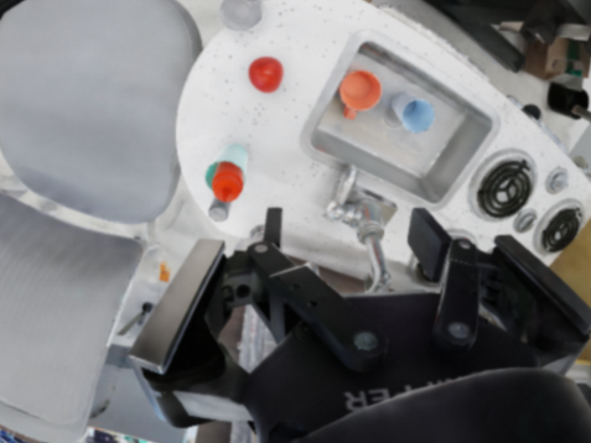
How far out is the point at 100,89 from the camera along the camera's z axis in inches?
17.44

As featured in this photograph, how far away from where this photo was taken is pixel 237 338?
1.205 feet

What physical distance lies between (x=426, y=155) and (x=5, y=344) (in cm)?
76.2

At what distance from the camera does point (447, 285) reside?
0.296ft

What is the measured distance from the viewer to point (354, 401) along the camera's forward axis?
64mm

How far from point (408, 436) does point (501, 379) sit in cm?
1.7

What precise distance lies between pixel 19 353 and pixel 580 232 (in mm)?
1062

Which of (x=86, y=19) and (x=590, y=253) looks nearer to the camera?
(x=86, y=19)

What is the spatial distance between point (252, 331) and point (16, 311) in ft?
1.363

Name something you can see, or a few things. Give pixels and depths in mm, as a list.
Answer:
- blue cup [420,115]: 426 mm
- faucet [379,280]: 338 mm
- tap lever [345,186]: 413 mm
- larger gray cylinder [244,9]: 268 mm
- red fruit [263,68]: 324 mm

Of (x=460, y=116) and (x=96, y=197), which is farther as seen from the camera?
(x=96, y=197)

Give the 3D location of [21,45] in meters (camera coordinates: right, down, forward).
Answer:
(-0.490, -0.314, 0.376)

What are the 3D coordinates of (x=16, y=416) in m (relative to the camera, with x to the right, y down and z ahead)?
(-0.444, 0.312, 0.317)

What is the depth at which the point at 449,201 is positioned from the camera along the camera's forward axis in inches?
18.35

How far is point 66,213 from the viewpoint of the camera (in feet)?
3.816

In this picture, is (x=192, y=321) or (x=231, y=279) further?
(x=231, y=279)

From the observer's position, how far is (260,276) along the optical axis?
10.9 cm

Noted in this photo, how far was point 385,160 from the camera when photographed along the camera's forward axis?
500mm
